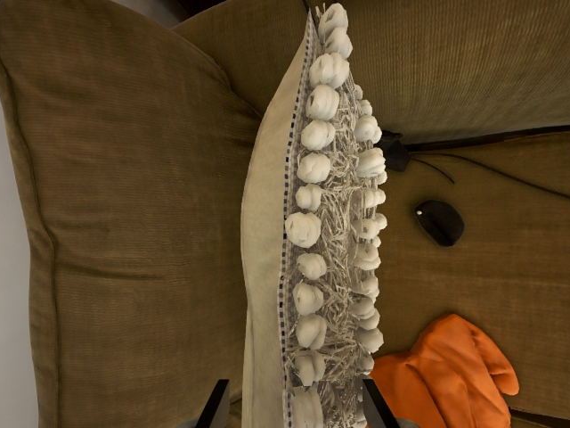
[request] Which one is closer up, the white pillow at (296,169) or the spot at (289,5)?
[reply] The white pillow at (296,169).
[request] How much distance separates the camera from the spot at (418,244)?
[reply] 456 millimeters.
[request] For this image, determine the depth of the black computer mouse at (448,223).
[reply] 402 millimeters.
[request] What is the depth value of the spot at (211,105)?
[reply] 329 millimeters.
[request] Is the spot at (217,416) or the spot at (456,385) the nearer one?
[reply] The spot at (217,416).
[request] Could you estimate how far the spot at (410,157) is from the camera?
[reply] 459 millimeters.
